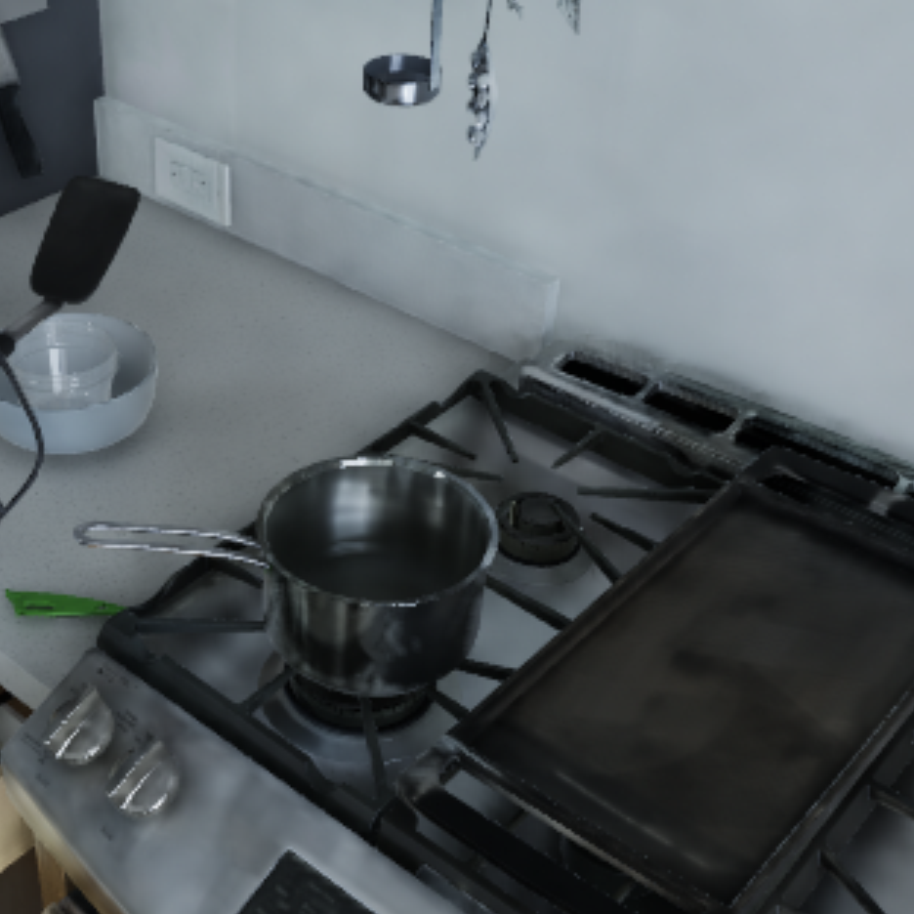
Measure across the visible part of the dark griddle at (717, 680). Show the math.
Real size ≈ 22.6 cm
Opposite edges: (606, 591), (850, 787)
Size in the image = √((850 - 606)² + (787 - 591)²) = 313 px
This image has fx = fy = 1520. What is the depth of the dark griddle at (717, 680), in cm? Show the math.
Depth = focal length · real size / size in the image = 1520 · 22.6 / 313 = 109.8 cm
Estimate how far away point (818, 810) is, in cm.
97.6
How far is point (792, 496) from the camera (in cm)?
130.0
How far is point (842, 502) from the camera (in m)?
1.273
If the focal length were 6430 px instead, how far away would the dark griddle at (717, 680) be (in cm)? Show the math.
Depth = focal length · real size / size in the image = 6430 · 22.6 / 313 = 464.3 cm
